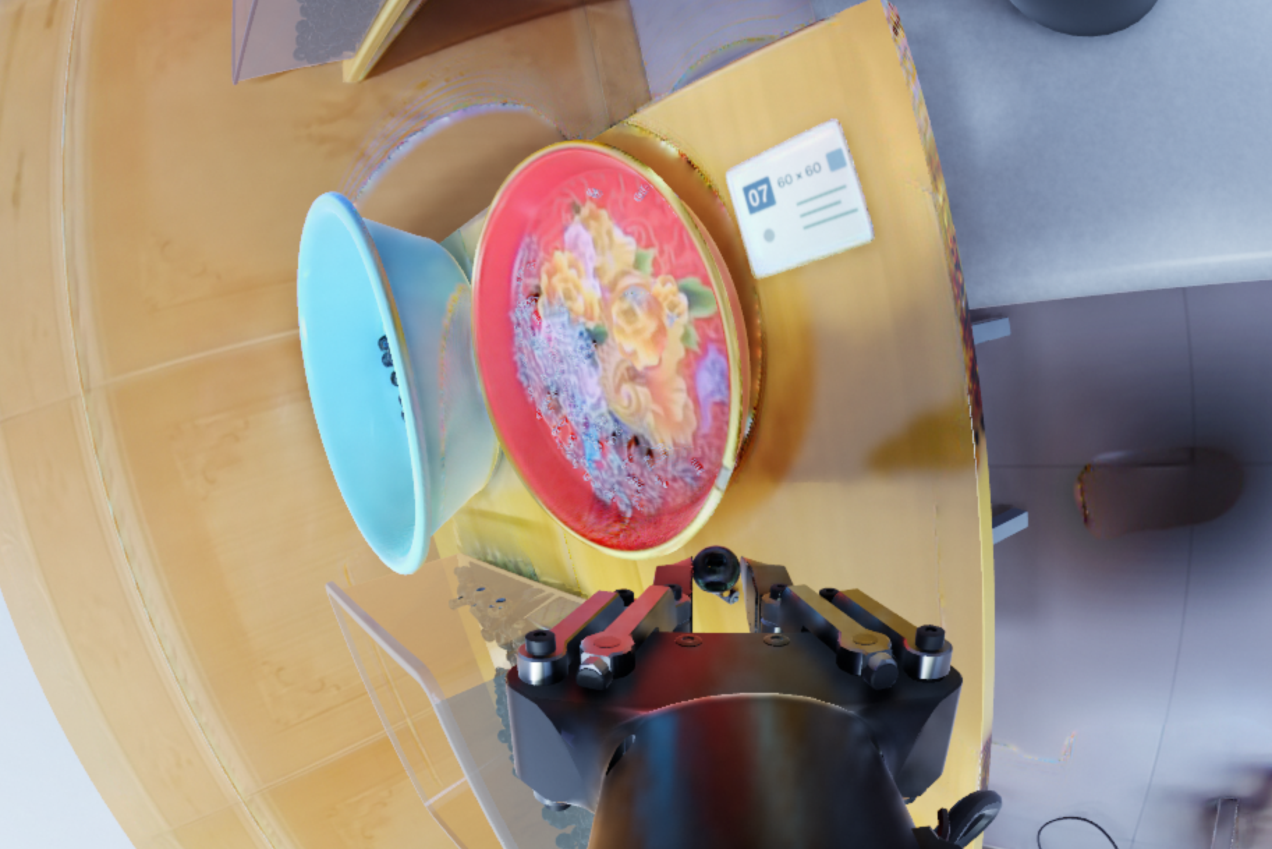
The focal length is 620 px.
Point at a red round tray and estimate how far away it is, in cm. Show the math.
Pixel: (659, 296)
Endpoints: (569, 141), (652, 558)
Size in pixels = √((652 - 569)² + (558 - 141)²) = 425 px
Physical size ≈ 21.7 cm
Distance from the camera = focal length × physical size / size in pixels = 620 × 21.7 / 425 = 31.7 cm
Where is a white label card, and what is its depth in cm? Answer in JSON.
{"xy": [805, 213], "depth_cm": 23.2}
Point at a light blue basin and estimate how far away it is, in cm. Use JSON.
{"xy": [348, 278], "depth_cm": 50.9}
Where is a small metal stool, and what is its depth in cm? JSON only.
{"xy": [1223, 842], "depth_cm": 43.5}
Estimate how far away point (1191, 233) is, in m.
0.291
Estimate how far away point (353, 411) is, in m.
0.561
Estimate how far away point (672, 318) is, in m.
0.297
